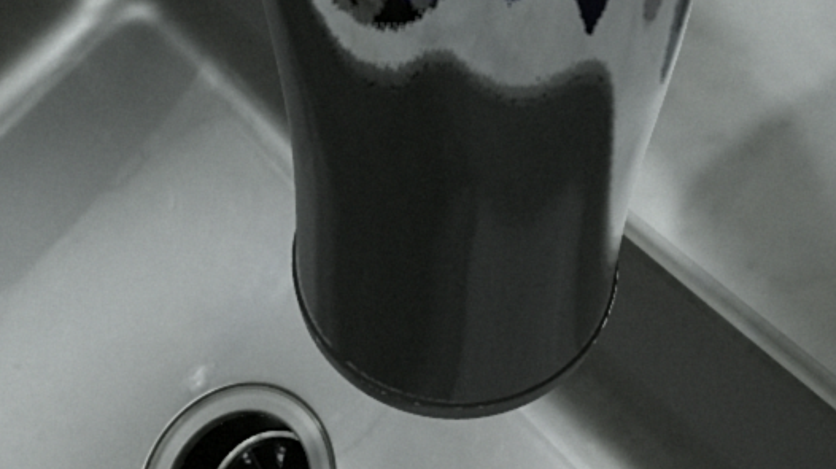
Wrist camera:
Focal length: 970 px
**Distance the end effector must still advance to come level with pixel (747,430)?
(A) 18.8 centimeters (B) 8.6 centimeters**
A

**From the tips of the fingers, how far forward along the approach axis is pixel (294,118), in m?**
0.005 meters

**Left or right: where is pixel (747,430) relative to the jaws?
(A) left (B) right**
B

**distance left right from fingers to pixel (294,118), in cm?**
left 1.4 centimeters

